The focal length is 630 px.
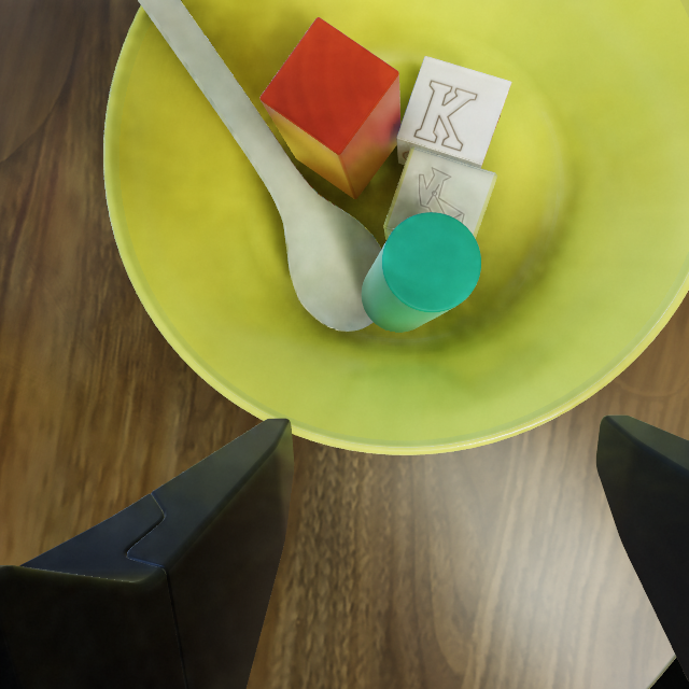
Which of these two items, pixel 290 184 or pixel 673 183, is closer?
pixel 673 183

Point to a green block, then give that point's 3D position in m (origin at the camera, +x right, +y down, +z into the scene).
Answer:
(411,277), at (0.019, -0.019, 0.174)

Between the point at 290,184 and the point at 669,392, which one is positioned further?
the point at 669,392

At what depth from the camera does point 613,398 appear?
9.12 inches

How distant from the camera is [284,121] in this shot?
18.7 centimetres

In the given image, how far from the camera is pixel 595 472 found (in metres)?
0.232

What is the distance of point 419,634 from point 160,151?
7.76 inches

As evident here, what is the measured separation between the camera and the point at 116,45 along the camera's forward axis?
0.253 meters

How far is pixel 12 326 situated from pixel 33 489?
6.7cm

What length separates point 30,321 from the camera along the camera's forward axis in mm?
257

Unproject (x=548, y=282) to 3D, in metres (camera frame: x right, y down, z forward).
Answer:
(0.072, -0.022, 0.220)

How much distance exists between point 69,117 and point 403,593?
0.759 feet

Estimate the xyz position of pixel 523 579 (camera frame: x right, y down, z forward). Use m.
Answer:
(0.067, 0.088, 0.235)

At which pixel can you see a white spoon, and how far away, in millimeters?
(323,234), 225 millimeters

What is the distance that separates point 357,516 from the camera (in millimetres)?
242

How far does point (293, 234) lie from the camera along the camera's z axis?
0.703ft

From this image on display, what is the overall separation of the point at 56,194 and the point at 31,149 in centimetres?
2.2

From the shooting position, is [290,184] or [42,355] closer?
[290,184]

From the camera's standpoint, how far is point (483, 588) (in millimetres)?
237
